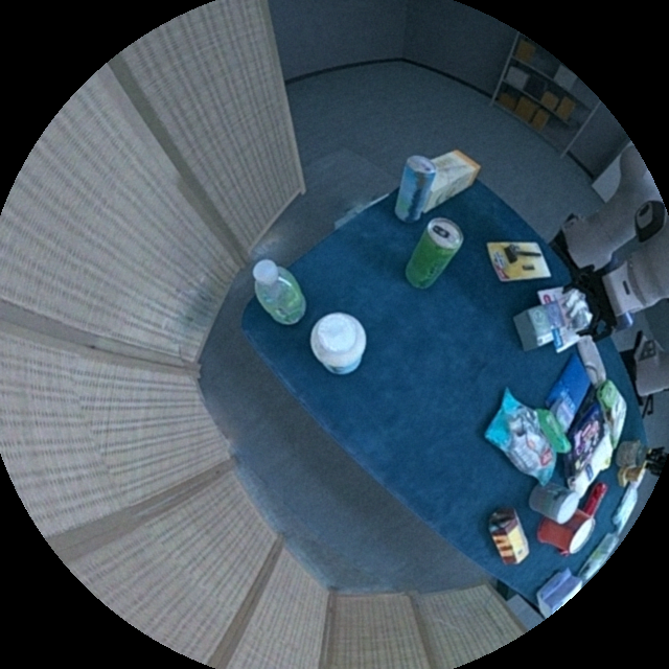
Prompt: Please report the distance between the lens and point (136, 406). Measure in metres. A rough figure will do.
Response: 0.63 meters

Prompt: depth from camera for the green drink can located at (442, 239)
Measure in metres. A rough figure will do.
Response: 0.30 meters

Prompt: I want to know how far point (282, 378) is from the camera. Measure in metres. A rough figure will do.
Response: 0.41 meters

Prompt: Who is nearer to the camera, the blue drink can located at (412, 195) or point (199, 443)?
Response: The blue drink can located at (412, 195)

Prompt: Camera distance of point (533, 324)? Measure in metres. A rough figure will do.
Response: 0.36 meters

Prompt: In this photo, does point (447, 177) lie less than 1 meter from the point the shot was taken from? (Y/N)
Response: Y

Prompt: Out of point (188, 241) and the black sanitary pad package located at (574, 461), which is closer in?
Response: The black sanitary pad package located at (574, 461)

